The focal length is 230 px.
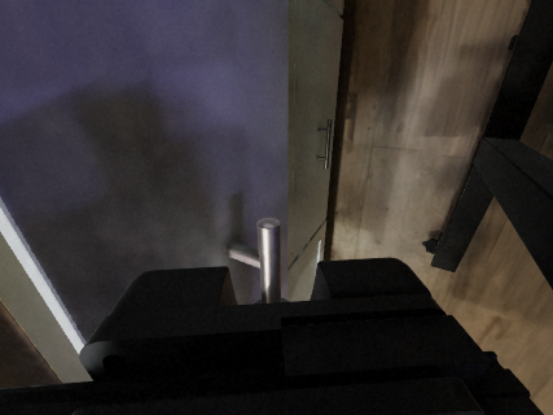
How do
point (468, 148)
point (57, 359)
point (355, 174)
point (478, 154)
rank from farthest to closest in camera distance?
1. point (355, 174)
2. point (468, 148)
3. point (478, 154)
4. point (57, 359)

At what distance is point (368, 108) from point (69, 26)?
0.861 meters

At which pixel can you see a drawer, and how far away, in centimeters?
(310,174), 63.3 centimeters

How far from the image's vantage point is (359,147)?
84.6 cm

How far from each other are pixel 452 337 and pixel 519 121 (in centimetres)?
75.5

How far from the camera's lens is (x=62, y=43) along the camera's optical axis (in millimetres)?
61

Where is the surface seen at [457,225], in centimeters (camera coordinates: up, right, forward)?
(-5.1, 53.4, 67.6)

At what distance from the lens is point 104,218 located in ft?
0.255

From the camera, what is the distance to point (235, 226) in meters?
0.143

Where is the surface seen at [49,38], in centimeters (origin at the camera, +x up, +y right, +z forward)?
(4.3, -5.7, 5.8)

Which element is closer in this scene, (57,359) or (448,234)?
(57,359)

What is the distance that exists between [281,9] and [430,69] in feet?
2.439

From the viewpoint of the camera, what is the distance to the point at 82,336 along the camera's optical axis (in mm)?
79

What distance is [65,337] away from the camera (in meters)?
0.216

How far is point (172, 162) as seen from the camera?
0.096 meters

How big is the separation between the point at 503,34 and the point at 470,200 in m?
0.417

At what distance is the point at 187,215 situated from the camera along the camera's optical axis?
4.27 inches
